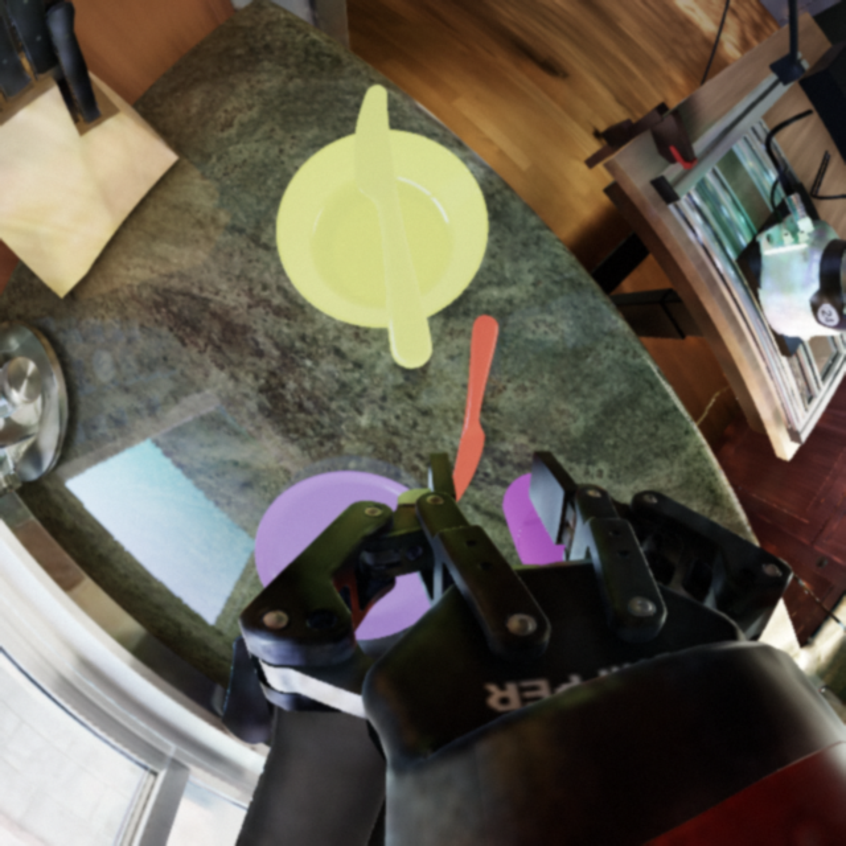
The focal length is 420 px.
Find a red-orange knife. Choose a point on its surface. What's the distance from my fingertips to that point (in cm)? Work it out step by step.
Where the fingertips would meet: at (488, 472), depth ≈ 17.2 cm
Red-orange knife: at (484, 353), depth ≈ 36.1 cm
Forward = object depth − fingertip depth = 36.1 − 17.2 = 18.9 cm
Right of the fingertips ≈ 2.6 cm
Down from the fingertips ≈ -8.0 cm
Distance = √(forward² + right² + down²) = √(18.9² + 2.6² + (-8.0)²) = 20.7 cm
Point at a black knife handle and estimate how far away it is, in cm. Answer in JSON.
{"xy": [86, 99], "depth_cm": 16.1}
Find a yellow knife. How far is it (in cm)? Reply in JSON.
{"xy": [373, 171], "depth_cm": 20.6}
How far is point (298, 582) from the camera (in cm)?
8.7
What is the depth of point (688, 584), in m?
0.106
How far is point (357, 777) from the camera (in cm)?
29.4
